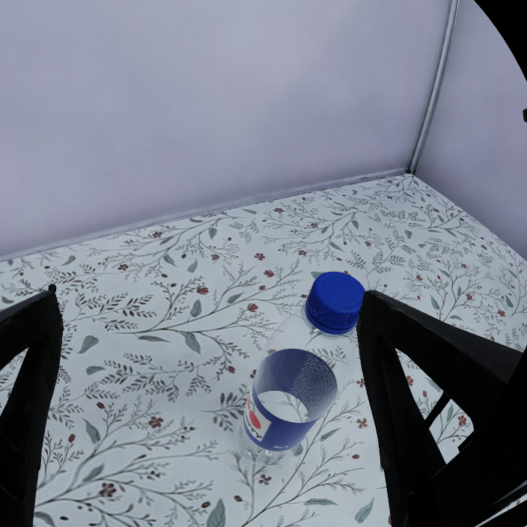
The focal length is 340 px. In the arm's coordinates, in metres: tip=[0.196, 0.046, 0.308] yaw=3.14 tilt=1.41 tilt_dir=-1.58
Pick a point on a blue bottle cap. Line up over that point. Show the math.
Blue bottle cap: pixel (339, 298)
Going straight down, the gripper lands at: (198, 485)
Gap right in the image ~ 0.065 m
Gap up in the image ~ 0.041 m
Image right, in the arm's axes = (cos(yaw), sin(yaw)) = (cos(3.14), sin(3.14)) = (-1.000, 0.002)
Image up, in the arm's axes = (-sin(yaw), cos(yaw)) = (-0.002, -1.000)
Move = gap right * image right + gap up * image up = 0.065 * (-1.000, 0.002) + 0.041 * (-0.002, -1.000) = (-0.065, -0.041) m
New position = tip + move = (0.196, 0.046) + (-0.065, -0.041) = (0.131, 0.005) m
Length of the move = sqrt((-0.065)**2 + (-0.041)**2) = 0.077 m
Lined up before the move (within 0.02 m)? 0.077 >= 0.02, so no
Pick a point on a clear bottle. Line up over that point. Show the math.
Clear bottle: pixel (290, 364)
Going straight down, the gripper lands at: (198, 485)
Gap right in the image ~ 0.048 m
Gap up in the image ~ 0.031 m
Image right, in the arm's axes = (cos(yaw), sin(yaw)) = (cos(3.14), sin(3.14)) = (-1.000, 0.002)
Image up, in the arm's axes = (-sin(yaw), cos(yaw)) = (-0.002, -1.000)
Move = gap right * image right + gap up * image up = 0.048 * (-1.000, 0.002) + 0.031 * (-0.002, -1.000) = (-0.048, -0.031) m
New position = tip + move = (0.196, 0.046) + (-0.048, -0.031) = (0.148, 0.015) m
Length of the move = sqrt((-0.048)**2 + (-0.031)**2) = 0.057 m
Lined up before the move (within 0.02 m)? 0.057 >= 0.02, so no
